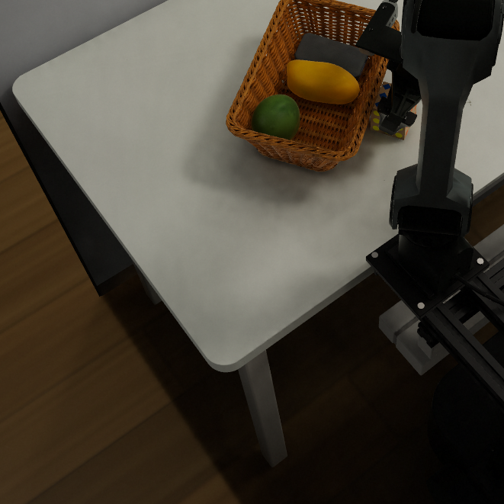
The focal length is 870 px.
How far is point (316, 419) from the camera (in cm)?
183.5
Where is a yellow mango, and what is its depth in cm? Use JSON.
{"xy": [317, 81], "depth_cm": 130.2}
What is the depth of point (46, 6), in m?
1.343
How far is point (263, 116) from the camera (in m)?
1.248
